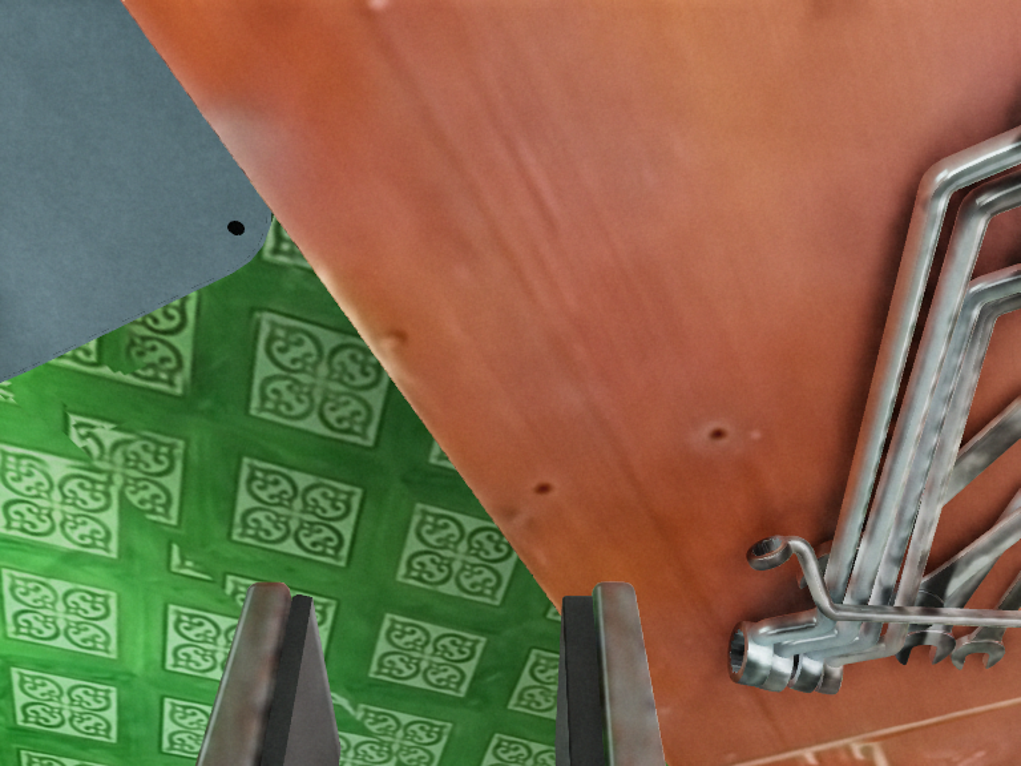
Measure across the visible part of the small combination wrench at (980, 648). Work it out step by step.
Actual span ≈ 2.0 cm
Edges: (954, 648), (1004, 648)
Span in the image = 1004 - 954 = 50 px
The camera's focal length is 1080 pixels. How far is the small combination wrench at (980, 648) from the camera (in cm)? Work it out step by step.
Distance from the camera = focal length × actual span / span in the image = 1080 × 2.0 / 50 = 43.2 cm
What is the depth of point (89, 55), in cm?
70.5
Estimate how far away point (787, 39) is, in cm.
27.3
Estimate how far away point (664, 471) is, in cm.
37.2
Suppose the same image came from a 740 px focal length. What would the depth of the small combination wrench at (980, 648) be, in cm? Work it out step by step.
Distance from the camera = focal length × actual span / span in the image = 740 × 2.0 / 50 = 29.6 cm
